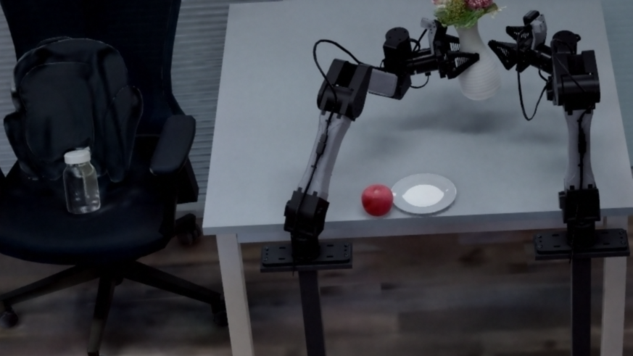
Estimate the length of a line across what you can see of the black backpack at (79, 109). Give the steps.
Actual span ≈ 35.0 cm
Opposite edges: (14, 107), (142, 111)
Apparent span = √((142 − 14)² + (111 − 107)²) = 128 px
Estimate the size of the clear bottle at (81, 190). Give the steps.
Actual span ≈ 13.4 cm
Opposite edges: (78, 163), (84, 213)
Apparent span = √((84 − 78)² + (213 − 163)²) = 50 px
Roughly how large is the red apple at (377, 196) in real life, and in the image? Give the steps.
Actual span ≈ 7.7 cm
Opposite edges: (377, 184), (377, 216)
Apparent span = 216 − 184 = 32 px
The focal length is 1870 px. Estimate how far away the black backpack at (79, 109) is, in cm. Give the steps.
Distance from the camera = focal length × actual span ÷ apparent span = 1870 × 35.0 ÷ 128 = 511.3 cm
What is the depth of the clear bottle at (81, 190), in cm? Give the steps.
Distance from the camera = focal length × actual span ÷ apparent span = 1870 × 13.4 ÷ 50 = 501.2 cm
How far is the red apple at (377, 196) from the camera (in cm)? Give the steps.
Distance from the camera = focal length × actual span ÷ apparent span = 1870 × 7.7 ÷ 32 = 450.0 cm
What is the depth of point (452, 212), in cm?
436.5
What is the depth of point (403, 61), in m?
4.471
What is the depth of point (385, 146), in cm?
460.0
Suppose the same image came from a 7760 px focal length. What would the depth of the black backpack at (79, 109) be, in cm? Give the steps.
Distance from the camera = focal length × actual span ÷ apparent span = 7760 × 35.0 ÷ 128 = 2121.9 cm
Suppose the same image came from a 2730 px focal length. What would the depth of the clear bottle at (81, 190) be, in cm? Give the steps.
Distance from the camera = focal length × actual span ÷ apparent span = 2730 × 13.4 ÷ 50 = 731.6 cm
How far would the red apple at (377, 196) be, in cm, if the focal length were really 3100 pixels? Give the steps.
Distance from the camera = focal length × actual span ÷ apparent span = 3100 × 7.7 ÷ 32 = 745.9 cm
